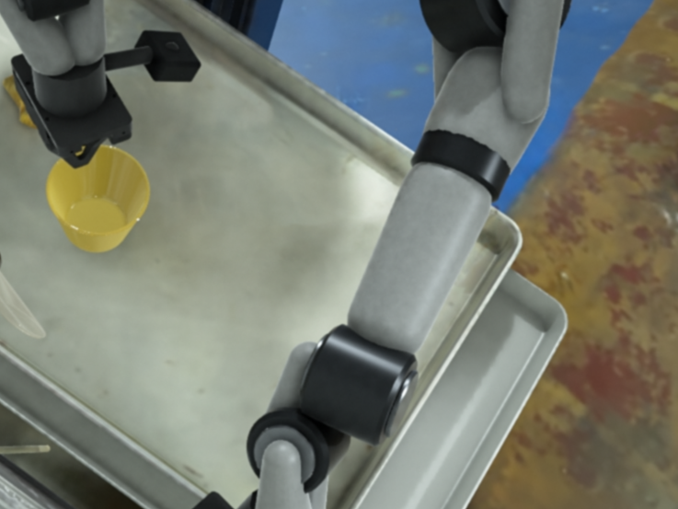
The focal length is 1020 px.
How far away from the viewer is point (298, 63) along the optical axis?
2054mm

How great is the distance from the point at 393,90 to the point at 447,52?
137.6 cm

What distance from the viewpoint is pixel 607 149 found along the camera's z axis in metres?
2.133

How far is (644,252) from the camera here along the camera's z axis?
2.055 meters

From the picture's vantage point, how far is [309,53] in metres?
2.068

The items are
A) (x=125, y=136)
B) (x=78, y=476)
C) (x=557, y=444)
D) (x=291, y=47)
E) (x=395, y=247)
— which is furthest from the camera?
(x=291, y=47)

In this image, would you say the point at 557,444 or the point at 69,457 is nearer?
the point at 69,457

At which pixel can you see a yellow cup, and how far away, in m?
(120, 188), 0.938 m

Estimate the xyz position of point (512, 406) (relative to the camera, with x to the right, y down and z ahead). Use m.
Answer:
(0.171, 0.150, 1.006)

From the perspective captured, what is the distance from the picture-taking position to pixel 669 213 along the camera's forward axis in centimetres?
210.6

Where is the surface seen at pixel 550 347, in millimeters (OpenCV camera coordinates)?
(213, 94, 1033)

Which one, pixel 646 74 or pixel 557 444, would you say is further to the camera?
pixel 646 74

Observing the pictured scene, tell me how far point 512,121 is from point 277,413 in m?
0.243

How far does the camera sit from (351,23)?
2.118 m

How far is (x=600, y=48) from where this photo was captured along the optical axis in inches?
87.96

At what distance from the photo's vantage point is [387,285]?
643 mm

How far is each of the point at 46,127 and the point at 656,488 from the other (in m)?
1.437

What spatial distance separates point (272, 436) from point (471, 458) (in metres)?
0.390
